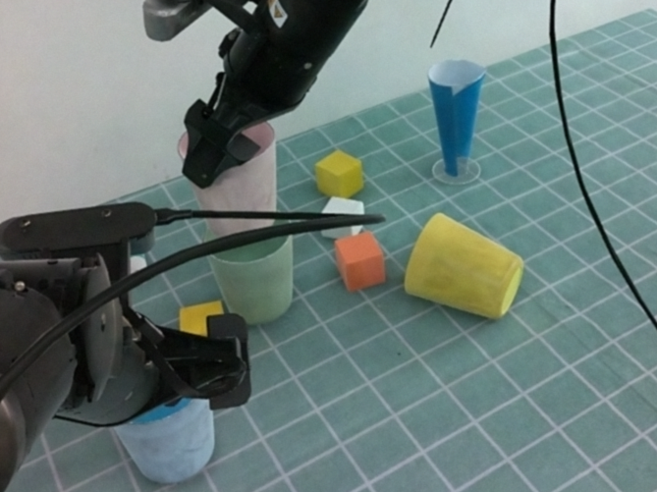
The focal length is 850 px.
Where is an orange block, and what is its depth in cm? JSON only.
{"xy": [365, 268], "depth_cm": 75.9}
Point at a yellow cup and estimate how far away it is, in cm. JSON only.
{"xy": [452, 263], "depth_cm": 70.5}
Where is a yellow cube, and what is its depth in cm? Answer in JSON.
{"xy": [347, 170], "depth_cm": 86.6}
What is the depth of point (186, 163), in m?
0.622
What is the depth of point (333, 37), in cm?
55.3
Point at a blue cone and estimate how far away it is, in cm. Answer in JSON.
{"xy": [459, 169], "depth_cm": 89.4}
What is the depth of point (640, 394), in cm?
65.7
